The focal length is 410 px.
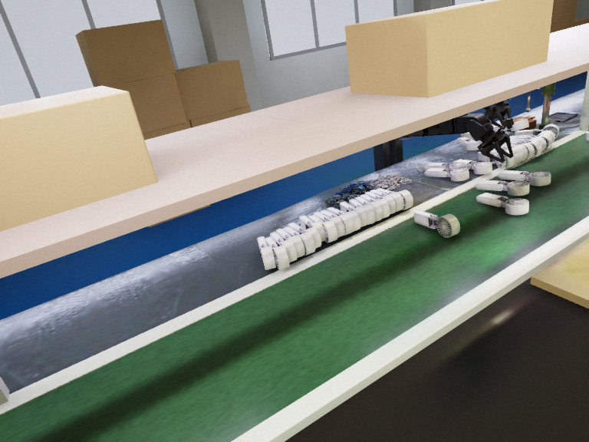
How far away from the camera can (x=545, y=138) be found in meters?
1.703

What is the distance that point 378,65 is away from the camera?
3.049 feet

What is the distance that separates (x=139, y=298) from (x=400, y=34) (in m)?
0.980

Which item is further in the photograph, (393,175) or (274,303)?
(393,175)

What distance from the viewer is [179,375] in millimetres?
896

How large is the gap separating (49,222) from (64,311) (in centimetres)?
80.8

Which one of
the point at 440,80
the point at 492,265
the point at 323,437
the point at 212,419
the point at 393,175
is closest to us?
the point at 323,437

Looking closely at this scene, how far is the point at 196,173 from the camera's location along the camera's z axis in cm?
61.2

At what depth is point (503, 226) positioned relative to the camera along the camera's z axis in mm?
1246

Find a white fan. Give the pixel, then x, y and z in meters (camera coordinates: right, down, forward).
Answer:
[521, 190], at (0.777, -0.104, 1.391)

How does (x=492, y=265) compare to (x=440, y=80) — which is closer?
(x=440, y=80)

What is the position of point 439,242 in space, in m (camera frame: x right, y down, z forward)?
(0.435, 0.066, 1.220)

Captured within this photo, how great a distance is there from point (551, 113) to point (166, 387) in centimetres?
235.9

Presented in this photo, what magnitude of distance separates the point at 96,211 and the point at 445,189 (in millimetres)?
1315

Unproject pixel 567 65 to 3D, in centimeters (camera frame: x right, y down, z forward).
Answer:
(62.0, -35.2, 92.0)

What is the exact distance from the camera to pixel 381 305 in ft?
3.294

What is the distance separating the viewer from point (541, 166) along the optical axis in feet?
5.267

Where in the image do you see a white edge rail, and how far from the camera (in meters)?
[122,351], 0.994 meters

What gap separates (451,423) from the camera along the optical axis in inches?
28.04
